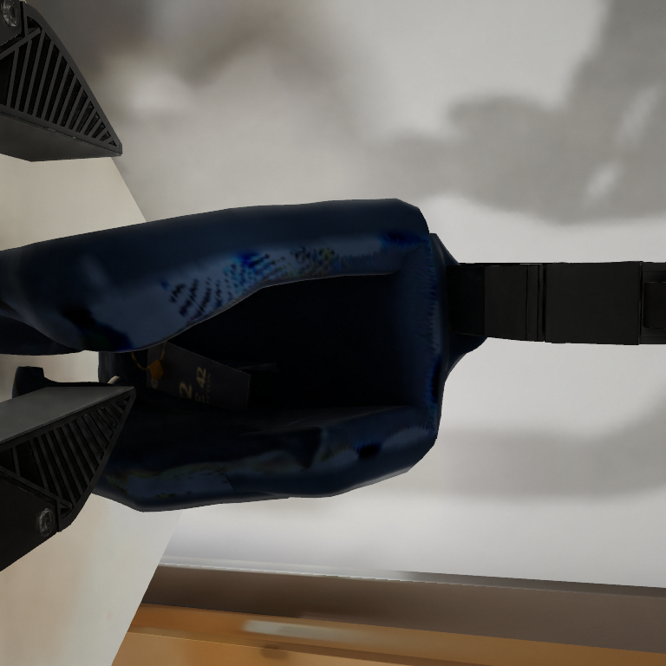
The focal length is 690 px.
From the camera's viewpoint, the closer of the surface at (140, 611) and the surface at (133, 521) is the surface at (133, 521).
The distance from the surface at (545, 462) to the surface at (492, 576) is 236 millimeters.
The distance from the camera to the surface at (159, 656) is 1206 millimeters.
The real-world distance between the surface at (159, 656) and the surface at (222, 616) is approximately 210 millimeters.
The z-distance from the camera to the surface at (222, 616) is 1090 millimeters.
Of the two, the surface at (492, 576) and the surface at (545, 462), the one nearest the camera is the surface at (545, 462).
